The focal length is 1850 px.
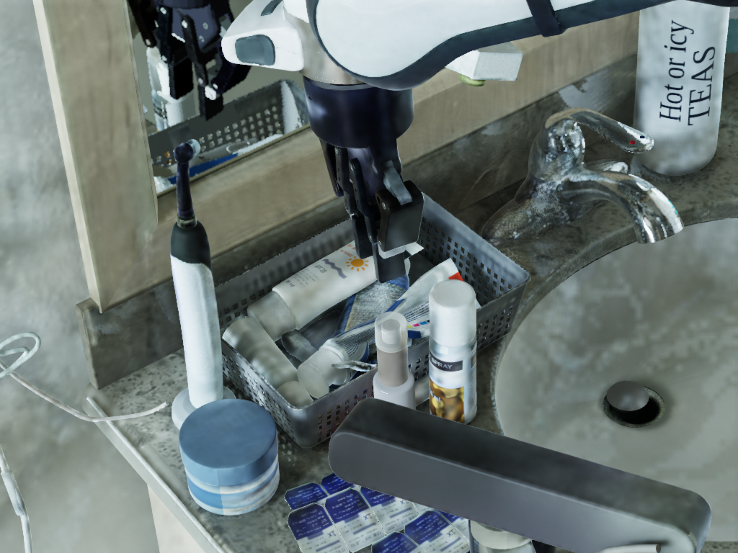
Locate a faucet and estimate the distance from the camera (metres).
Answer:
(606,176), 1.507 metres

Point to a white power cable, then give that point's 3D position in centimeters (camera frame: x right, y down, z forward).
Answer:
[16,363], at (-25.8, 6.4, 135.8)

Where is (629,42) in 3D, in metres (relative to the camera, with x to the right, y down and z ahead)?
(0.226, -0.204, 1.610)

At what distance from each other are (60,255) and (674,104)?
0.536 metres

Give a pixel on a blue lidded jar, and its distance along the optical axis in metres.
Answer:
(207,498), 1.339 metres

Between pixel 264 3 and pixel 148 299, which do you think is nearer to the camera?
pixel 264 3

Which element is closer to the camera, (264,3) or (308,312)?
(264,3)

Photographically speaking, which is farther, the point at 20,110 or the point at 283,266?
the point at 283,266

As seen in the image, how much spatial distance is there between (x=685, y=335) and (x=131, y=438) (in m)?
0.531

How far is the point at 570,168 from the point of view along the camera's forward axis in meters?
1.545

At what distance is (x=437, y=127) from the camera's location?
151.8cm

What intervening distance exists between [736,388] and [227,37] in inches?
23.91

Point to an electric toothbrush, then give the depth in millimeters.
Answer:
(196, 327), 1351 millimeters

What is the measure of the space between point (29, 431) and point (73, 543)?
0.145 meters

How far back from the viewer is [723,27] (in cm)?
152.2

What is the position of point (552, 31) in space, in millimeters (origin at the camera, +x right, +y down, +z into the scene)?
(104, -139, 1051)

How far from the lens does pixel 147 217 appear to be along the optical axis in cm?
137.7

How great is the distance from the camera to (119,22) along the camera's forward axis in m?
1.267

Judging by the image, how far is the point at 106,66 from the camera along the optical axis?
1.280 m

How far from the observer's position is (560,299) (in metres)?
1.562

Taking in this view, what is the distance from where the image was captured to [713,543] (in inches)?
51.48
